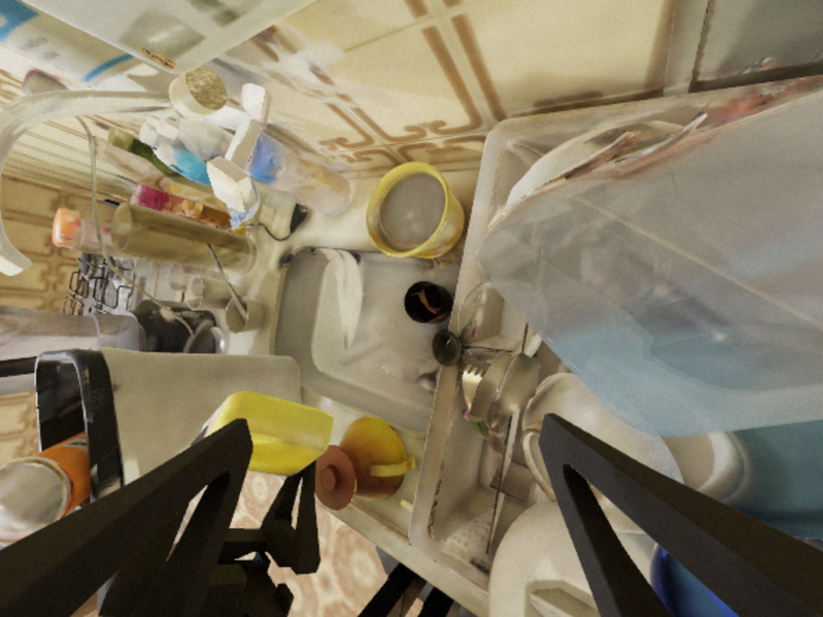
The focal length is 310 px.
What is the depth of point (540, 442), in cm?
10.5
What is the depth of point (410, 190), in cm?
39.7
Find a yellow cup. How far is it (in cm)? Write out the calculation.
Position in the image: (401, 211)
Endpoints: (366, 210), (463, 210)
Size in the image = 463 − 366 = 97 px
Actual size ≈ 12.6 cm
Depth = focal length × actual size ÷ size in the image = 310 × 12.6 ÷ 97 = 40.3 cm
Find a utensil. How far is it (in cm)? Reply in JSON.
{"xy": [514, 394], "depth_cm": 27.0}
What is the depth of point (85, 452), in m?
0.321
